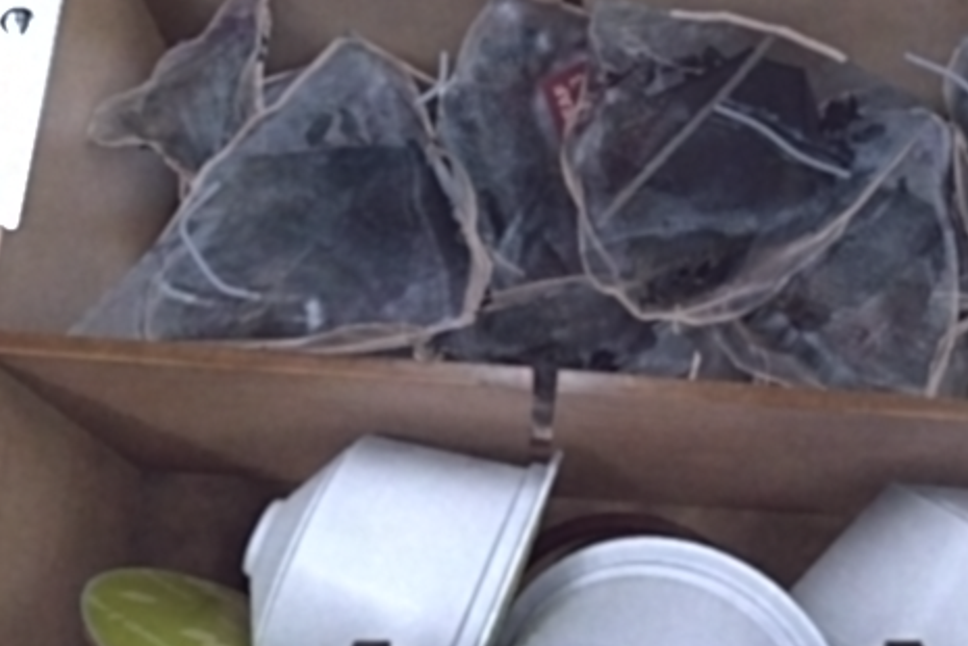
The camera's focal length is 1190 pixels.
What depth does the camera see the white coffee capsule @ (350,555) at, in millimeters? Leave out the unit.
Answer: 150
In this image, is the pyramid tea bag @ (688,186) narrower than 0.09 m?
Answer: yes
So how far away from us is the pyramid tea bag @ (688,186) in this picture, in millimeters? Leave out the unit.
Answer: 160
